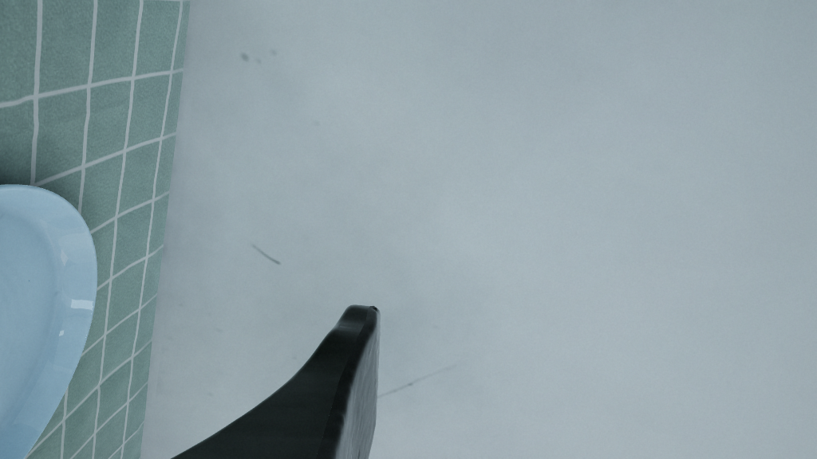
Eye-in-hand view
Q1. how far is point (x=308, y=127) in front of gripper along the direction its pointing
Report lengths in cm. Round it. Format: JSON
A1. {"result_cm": 30}

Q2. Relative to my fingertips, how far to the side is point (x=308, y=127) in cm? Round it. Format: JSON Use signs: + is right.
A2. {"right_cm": -12}

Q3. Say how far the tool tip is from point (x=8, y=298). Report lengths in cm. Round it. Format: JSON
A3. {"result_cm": 30}

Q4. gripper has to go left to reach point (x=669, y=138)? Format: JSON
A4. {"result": false}

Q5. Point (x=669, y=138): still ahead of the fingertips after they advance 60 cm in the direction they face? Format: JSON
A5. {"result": false}

